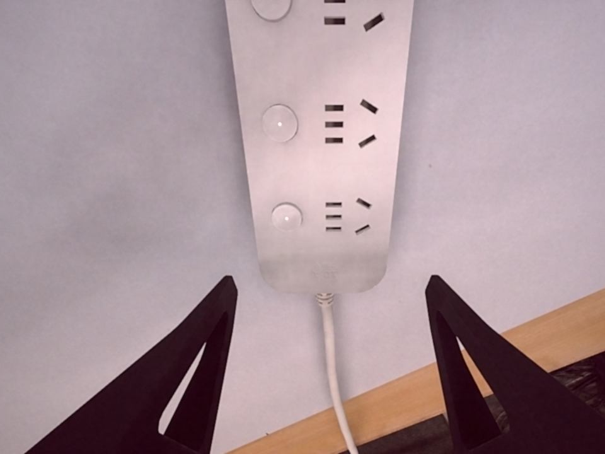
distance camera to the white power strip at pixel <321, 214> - 134 mm
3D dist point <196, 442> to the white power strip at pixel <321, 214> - 101 mm
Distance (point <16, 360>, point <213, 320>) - 234 mm
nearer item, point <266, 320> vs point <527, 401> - point <527, 401>
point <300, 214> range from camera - 132 mm
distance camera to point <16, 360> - 237 mm
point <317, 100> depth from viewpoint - 113 mm
